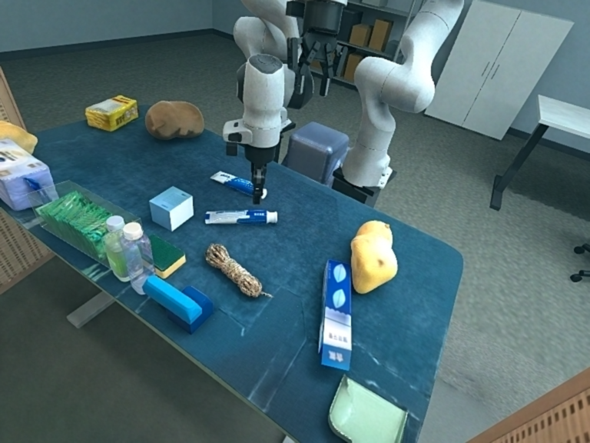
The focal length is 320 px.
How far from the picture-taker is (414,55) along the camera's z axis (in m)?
0.898

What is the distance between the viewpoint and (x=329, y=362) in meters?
0.600

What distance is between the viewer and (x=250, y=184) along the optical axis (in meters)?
1.000

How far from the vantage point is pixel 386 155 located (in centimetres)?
113.2

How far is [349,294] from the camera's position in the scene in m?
0.720

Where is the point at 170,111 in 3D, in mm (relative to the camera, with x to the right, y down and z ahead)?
(-424, -375, 1100)

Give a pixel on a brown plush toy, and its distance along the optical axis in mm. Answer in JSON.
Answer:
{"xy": [173, 116], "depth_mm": 1103}

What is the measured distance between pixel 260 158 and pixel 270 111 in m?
0.116

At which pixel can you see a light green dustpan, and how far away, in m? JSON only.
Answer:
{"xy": [365, 411], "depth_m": 0.583}

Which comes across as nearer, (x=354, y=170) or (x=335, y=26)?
(x=335, y=26)

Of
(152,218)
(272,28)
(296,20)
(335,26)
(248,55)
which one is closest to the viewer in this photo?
(335,26)

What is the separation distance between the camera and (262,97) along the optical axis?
0.661 metres

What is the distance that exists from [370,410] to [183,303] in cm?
39.8

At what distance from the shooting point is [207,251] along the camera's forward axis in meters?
0.780

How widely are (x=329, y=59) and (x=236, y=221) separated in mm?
469

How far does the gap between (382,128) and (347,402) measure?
2.529 feet

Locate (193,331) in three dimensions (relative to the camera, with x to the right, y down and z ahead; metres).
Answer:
(-0.203, 0.221, 0.645)

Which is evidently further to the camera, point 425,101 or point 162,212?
point 425,101

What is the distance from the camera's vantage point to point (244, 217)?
0.895 metres

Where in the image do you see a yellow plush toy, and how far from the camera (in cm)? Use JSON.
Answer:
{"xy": [370, 249], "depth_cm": 75.3}
